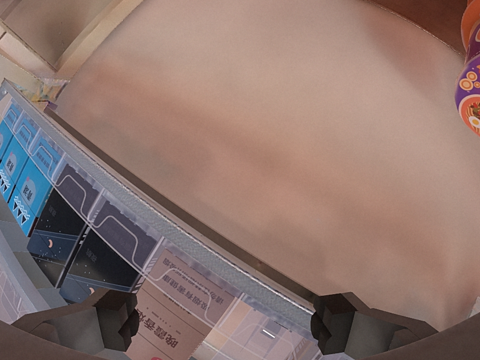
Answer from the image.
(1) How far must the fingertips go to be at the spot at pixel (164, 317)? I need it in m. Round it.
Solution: about 0.08 m
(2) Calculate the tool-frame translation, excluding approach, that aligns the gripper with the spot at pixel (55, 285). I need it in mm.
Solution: left by 143 mm, down by 39 mm
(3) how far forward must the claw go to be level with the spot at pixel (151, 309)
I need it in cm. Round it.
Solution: about 6 cm
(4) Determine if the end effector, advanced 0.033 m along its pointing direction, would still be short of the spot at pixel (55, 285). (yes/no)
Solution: yes
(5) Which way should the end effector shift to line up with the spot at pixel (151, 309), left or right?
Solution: left
